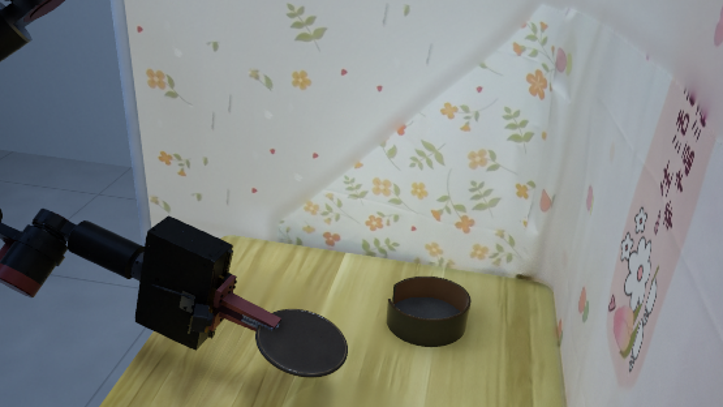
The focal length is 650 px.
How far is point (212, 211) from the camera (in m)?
1.151
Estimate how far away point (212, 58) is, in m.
1.010
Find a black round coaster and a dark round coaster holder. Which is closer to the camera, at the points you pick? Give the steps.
Black round coaster: pixel (311, 352), depth ≈ 75.1 cm
Dark round coaster holder: pixel (439, 304), depth ≈ 99.8 cm
Depths: 75.1 < 99.8
Closer: black round coaster
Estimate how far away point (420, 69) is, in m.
0.953
